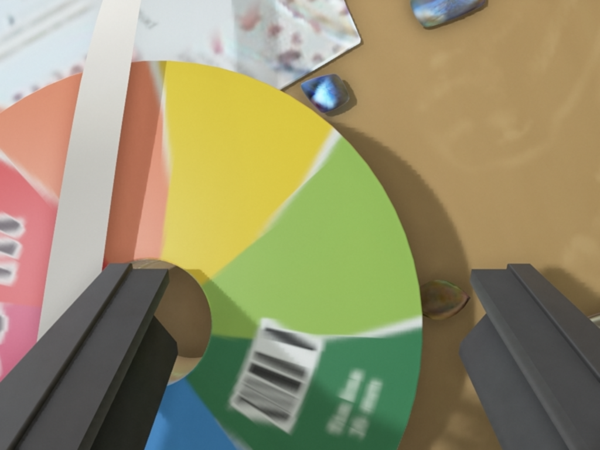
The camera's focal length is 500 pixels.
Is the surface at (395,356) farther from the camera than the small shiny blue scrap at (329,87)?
no

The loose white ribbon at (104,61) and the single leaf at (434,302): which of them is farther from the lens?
The single leaf.

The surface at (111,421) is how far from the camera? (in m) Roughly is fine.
The surface at (111,421) sits about 0.08 meters away.

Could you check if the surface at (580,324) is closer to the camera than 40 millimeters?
no

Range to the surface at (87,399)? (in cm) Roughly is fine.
The depth is 7 centimeters.

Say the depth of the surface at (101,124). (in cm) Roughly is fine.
The camera is 11 centimeters from the surface at (101,124).

